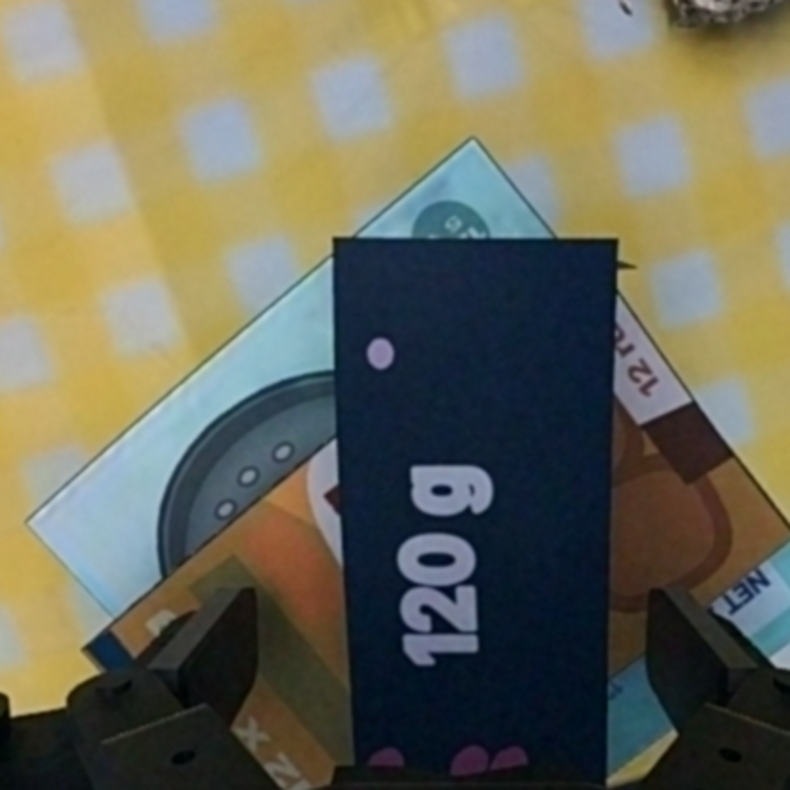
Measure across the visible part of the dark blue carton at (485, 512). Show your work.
Physical size ≈ 4.8 cm
Endpoints: (339, 511), (611, 513)
Apparent size = √((611 - 339)² + (513 - 511)²) = 272 px
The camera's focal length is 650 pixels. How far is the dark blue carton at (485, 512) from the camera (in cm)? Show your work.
Depth = focal length × physical size / apparent size = 650 × 4.8 / 272 = 11.5 cm
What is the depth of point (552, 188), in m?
0.262
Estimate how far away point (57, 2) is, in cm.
24.9
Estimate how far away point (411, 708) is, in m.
0.120
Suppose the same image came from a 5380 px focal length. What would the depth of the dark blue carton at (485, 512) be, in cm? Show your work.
Depth = focal length × physical size / apparent size = 5380 × 4.8 / 272 = 94.9 cm
